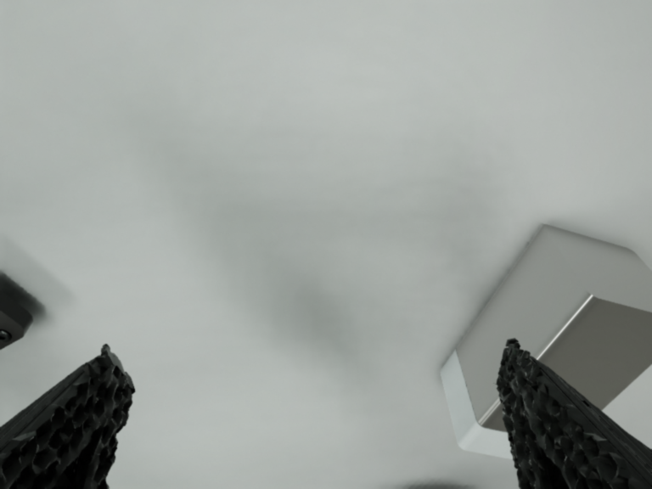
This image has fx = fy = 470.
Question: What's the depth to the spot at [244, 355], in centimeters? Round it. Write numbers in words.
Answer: thirty-one centimetres

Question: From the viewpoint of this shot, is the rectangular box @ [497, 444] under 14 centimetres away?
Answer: no

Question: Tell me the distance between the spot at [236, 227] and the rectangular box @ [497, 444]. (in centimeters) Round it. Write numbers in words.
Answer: nineteen centimetres

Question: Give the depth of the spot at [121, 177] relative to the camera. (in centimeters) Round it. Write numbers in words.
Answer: twenty-four centimetres

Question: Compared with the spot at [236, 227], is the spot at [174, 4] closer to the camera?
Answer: yes

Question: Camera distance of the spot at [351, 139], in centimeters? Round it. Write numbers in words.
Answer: twenty-three centimetres

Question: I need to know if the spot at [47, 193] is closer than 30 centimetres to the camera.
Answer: yes

